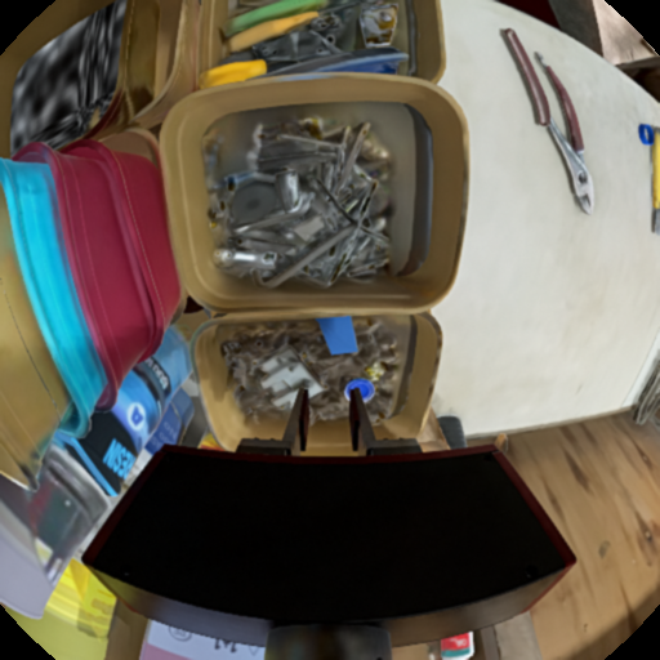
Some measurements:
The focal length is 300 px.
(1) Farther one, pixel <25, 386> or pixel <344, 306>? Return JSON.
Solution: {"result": "pixel <344, 306>"}
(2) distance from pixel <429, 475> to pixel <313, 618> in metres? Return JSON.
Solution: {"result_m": 0.072}
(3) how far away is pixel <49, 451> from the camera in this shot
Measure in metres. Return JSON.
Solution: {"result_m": 0.122}
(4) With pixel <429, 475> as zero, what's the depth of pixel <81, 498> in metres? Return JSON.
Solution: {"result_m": 0.025}
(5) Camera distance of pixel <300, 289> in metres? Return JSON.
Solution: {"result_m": 0.224}
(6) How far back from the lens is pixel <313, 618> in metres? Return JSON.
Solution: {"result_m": 0.050}
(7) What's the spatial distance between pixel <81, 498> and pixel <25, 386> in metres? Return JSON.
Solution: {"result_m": 0.111}
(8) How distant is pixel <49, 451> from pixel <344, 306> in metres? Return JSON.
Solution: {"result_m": 0.236}
